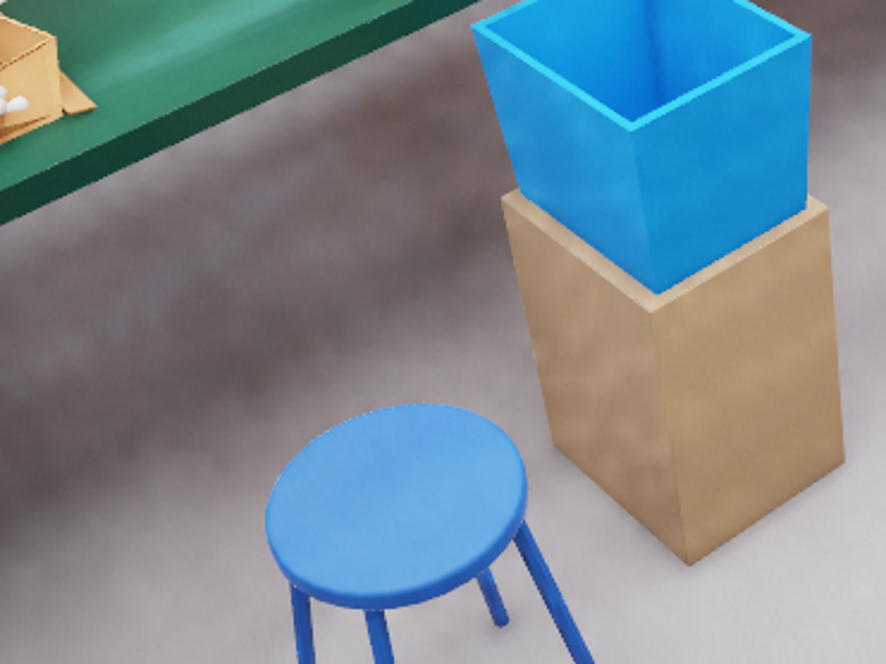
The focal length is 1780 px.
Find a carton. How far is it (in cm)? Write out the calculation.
Position in the image: (741, 407)
Endpoints: (540, 381), (837, 361)
Size in the image = √((837 − 540)² + (381 − 361)²) = 298 px
Real size ≈ 41.7 cm
Distance from the camera = focal length × real size ÷ size in the image = 1780 × 41.7 ÷ 298 = 249.1 cm
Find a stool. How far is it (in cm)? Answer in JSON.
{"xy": [345, 512], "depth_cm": 187.1}
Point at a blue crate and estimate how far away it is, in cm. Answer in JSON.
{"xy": [657, 84], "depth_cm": 233.5}
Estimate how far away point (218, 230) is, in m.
3.061
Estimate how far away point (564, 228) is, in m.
2.217
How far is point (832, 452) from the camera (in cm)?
244.3
